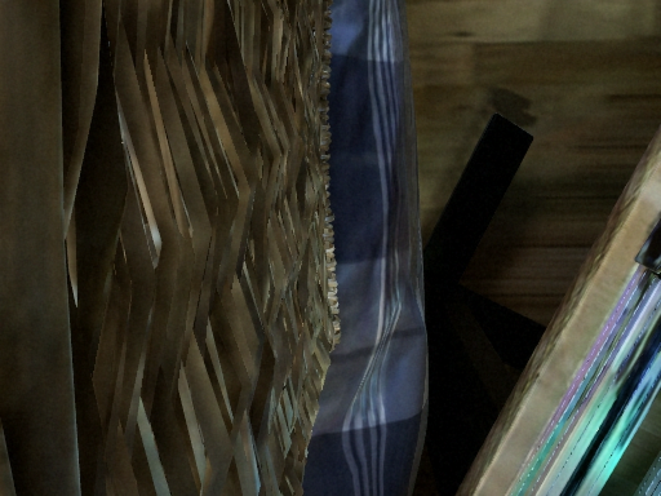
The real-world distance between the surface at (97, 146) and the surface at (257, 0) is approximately 207 millimeters.
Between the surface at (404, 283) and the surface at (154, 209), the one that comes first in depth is the surface at (154, 209).
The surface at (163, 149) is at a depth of 104 millimeters.
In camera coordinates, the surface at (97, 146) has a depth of 62 millimeters.
